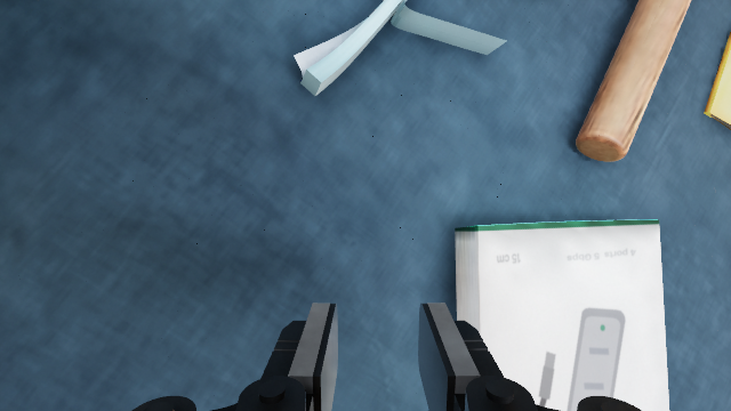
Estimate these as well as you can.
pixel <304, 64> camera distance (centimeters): 19
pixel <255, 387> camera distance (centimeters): 8
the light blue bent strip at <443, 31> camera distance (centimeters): 21
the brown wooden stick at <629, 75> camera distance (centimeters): 22
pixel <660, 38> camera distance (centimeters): 23
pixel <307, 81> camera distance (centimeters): 19
